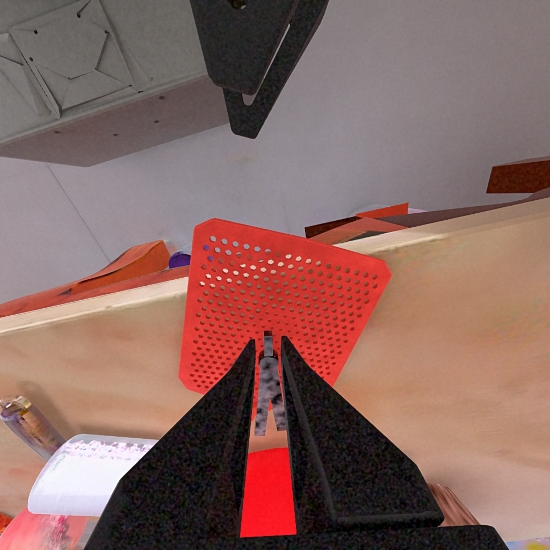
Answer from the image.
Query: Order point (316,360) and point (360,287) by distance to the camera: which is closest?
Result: point (360,287)
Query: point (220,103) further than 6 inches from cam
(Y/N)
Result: Y
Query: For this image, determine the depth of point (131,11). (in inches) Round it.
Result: 9 inches
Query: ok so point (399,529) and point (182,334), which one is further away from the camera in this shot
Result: point (182,334)
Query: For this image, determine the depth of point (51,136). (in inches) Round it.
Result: 11 inches
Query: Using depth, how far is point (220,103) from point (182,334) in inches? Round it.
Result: 16 inches
